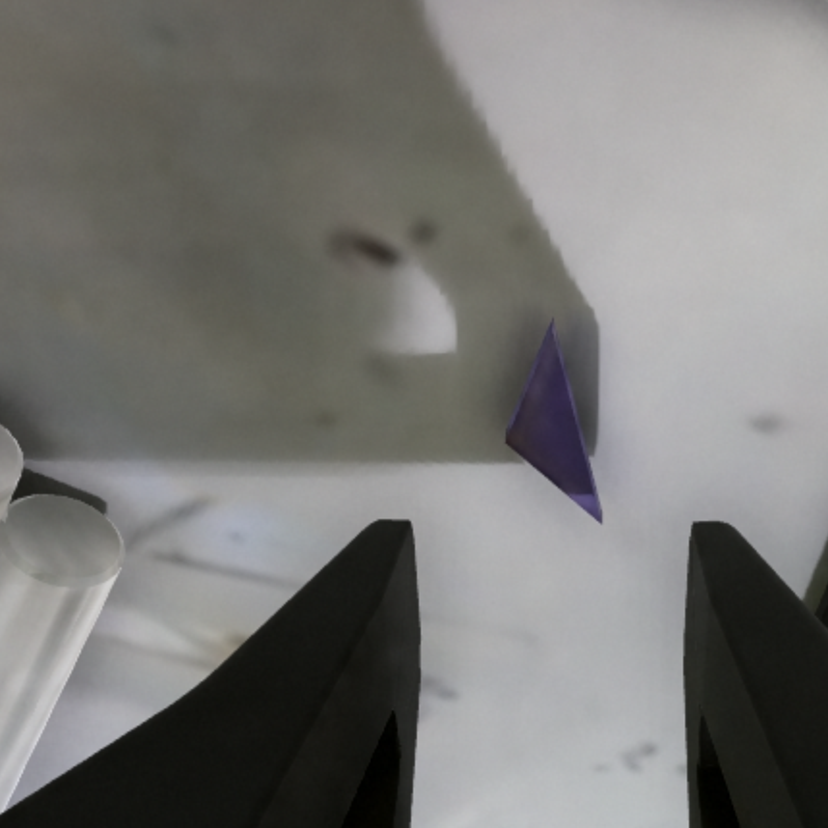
Input: How far from the tips of my gripper is point (736,265)? Round it.
Output: Around 3cm, I'd say.
Input: I need to know whether point (166,388) is less than 6cm from the hand's fingertips. True or false?
Output: True
Input: Forward gap along the gripper's pointing direction between gripper tips and point (595,622)? Round it.
Output: 2cm in the pointing direction.
Input: Follow the gripper's pointing line: does it get within 4cm of point (595,622)? True or false?
Output: True
